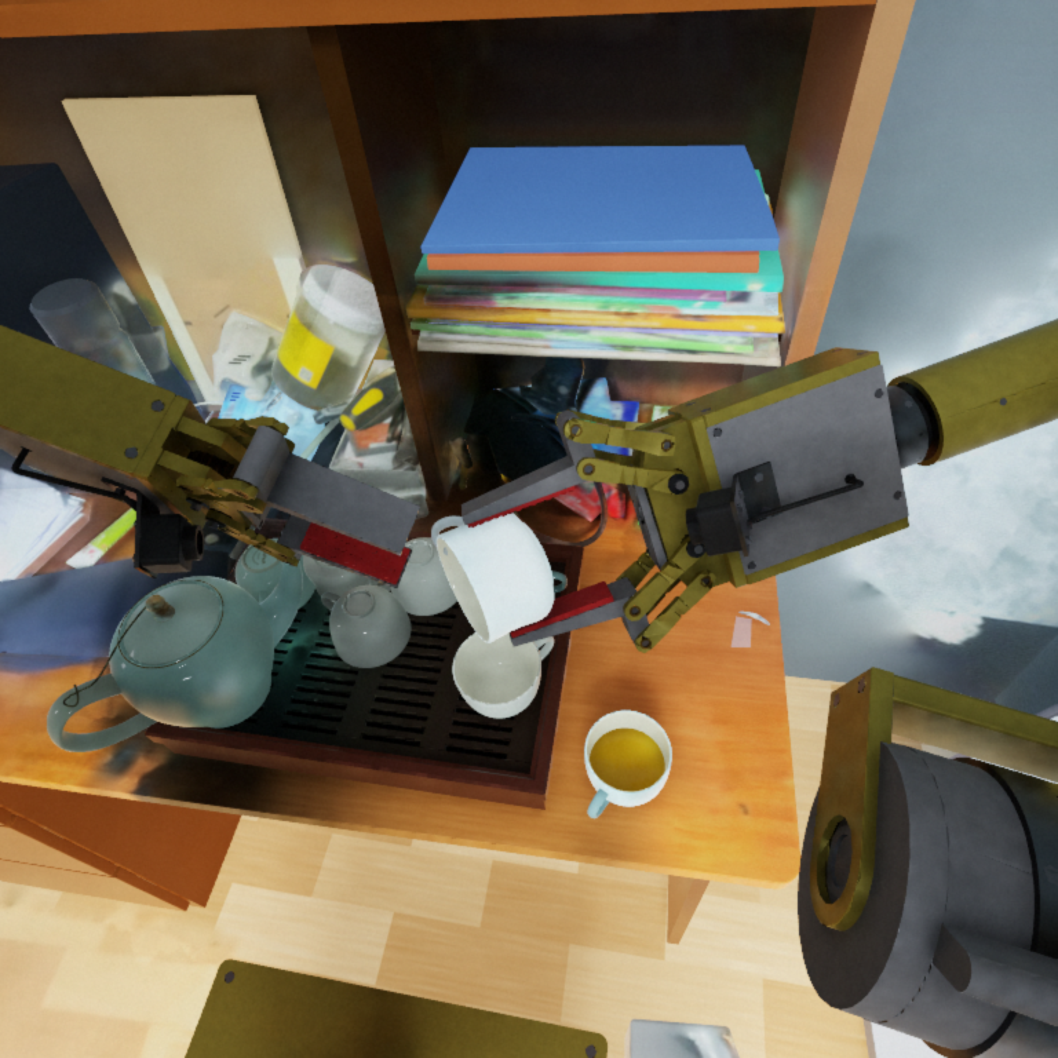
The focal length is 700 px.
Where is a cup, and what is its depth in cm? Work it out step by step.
Location: (617, 744)
Edges: (625, 711), (630, 807)
Apparent span = √((630 − 625)² + (807 − 711)²) = 96 px
Actual span ≈ 6.7 cm
Depth = focal length × actual span / apparent span = 700 × 6.7 / 96 = 48.9 cm
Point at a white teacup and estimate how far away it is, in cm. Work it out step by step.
Location: (500, 548)
Edges: (477, 525), (523, 626)
Apparent span = √((523 − 477)² + (626 − 525)²) = 111 px
Actual span ≈ 5.5 cm
Depth = focal length × actual span / apparent span = 700 × 5.5 / 111 = 34.7 cm
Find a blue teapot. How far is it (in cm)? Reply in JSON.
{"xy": [233, 659], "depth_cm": 48.3}
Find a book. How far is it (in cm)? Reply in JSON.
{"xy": [773, 267], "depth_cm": 48.7}
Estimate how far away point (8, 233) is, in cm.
61.6
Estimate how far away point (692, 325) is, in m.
0.501
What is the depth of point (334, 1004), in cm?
86.5
